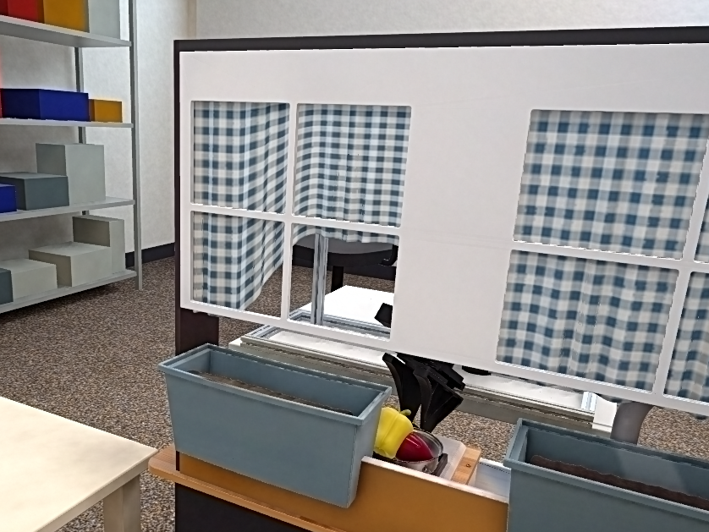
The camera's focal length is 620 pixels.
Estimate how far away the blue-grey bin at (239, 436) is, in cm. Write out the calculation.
True size ~ 24.9 cm
Edges: (166, 386), (373, 449)
Apparent size = sqrt((373 - 166)**2 + (449 - 386)**2) = 216 px
Depth = focal length * true size / apparent size = 620 * 24.9 / 216 = 71.5 cm
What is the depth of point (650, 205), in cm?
51.0
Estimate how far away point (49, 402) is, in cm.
219.7
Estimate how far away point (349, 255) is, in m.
2.554
